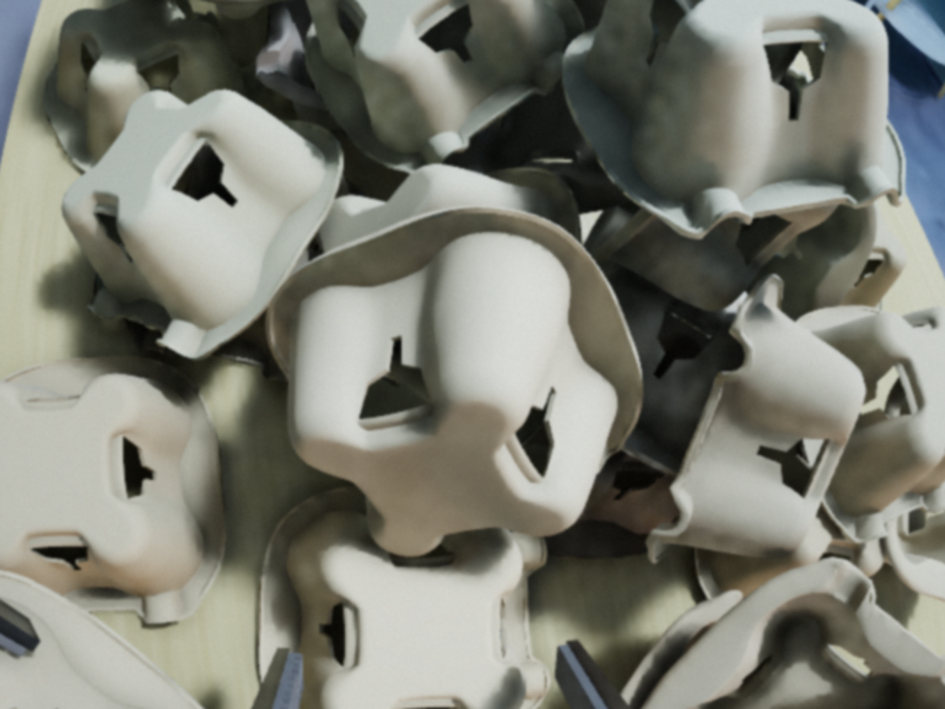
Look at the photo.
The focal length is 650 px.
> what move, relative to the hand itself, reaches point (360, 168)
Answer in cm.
2.4 centimetres left, then 17.6 centimetres up, then 13.5 centimetres forward
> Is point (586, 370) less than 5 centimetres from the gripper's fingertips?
No
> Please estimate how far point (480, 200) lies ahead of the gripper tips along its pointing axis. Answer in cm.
Around 2.1 centimetres
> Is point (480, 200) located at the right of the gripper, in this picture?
Yes
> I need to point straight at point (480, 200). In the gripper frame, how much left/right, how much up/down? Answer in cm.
1.6 centimetres right, then 13.7 centimetres up
